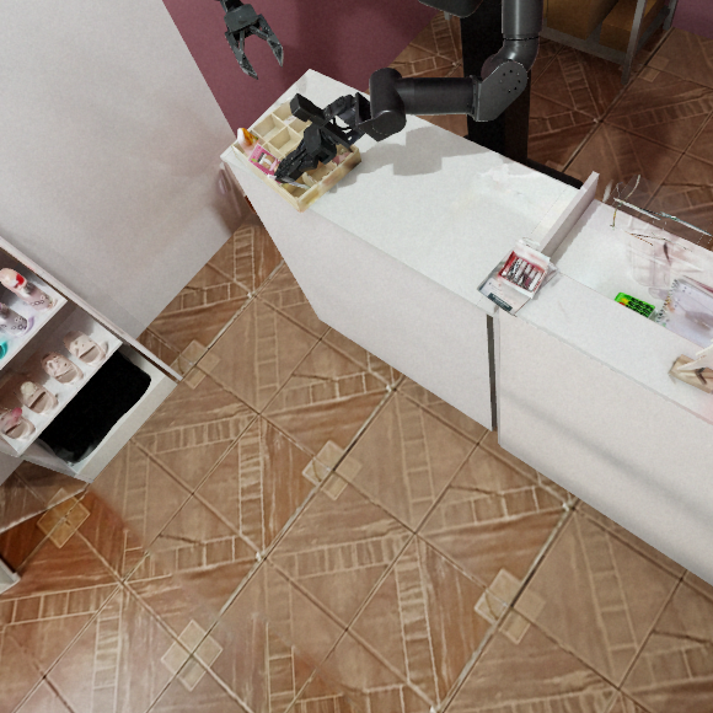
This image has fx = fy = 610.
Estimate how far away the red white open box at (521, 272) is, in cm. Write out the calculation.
Actual size ≈ 8.9 cm
Opposite edges: (513, 288), (535, 249)
Apparent size = √((535 - 513)² + (288 - 249)²) = 45 px
Depth = focal length · actual size / apparent size = 610 · 8.9 / 45 = 120.6 cm
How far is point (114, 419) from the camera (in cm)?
240.0
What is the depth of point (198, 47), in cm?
220.2
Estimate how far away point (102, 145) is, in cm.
209.8
